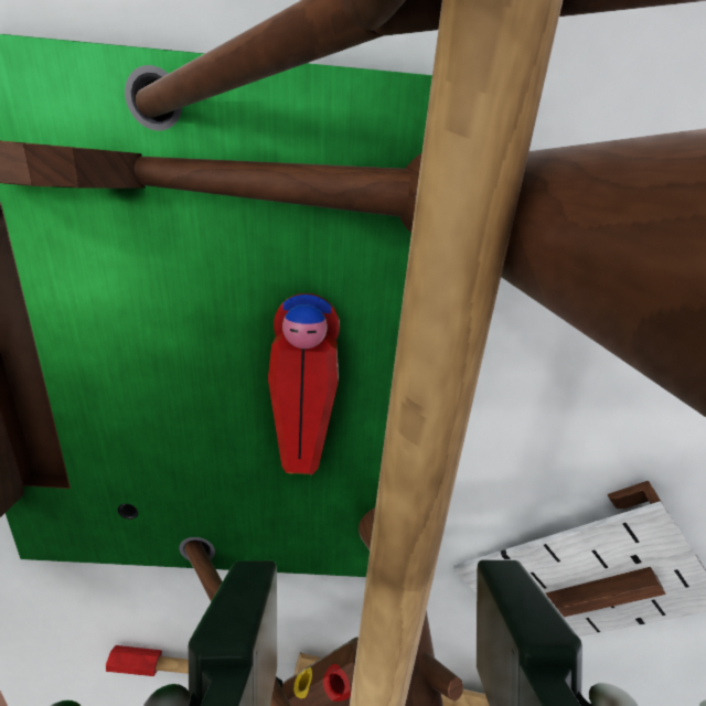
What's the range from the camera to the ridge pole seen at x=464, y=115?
49 mm
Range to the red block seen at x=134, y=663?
279 mm
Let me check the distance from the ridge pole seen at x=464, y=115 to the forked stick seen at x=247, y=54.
62 mm
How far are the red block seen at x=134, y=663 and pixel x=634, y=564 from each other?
322 mm
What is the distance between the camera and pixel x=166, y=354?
186 mm
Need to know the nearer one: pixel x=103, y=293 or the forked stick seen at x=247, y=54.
the forked stick seen at x=247, y=54
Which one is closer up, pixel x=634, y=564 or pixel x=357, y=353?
pixel x=357, y=353
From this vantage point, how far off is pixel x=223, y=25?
150 mm
